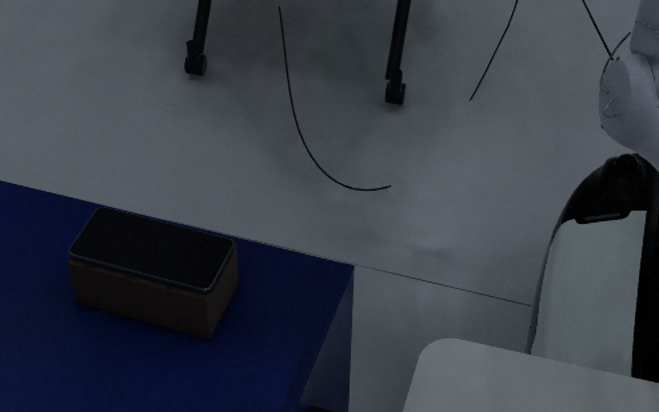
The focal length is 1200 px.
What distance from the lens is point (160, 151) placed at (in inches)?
106.63

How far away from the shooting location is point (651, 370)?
2105 millimetres

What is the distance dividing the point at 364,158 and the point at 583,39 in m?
0.728

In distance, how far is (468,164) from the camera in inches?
105.91

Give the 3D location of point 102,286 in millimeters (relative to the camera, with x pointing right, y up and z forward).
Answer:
(-232, -82, 1223)

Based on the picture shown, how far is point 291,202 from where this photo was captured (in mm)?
2596

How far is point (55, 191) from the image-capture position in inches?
102.78

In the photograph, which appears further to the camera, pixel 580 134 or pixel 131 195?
pixel 580 134

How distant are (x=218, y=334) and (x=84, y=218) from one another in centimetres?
23.2

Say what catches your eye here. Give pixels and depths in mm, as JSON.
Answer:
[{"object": "brown cardboard box", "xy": [170, 314], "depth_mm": 1218}]

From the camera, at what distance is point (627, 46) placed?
9.899 ft

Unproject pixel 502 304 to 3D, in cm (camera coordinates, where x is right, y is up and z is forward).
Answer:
(34.6, -19.8, 239.3)

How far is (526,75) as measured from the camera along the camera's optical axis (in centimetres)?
292.6

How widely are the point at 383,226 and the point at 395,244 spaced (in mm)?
60

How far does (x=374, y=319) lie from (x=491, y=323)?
232 mm

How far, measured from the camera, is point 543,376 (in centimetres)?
138.1

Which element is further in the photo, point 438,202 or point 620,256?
point 438,202

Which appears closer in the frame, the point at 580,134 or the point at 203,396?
the point at 203,396
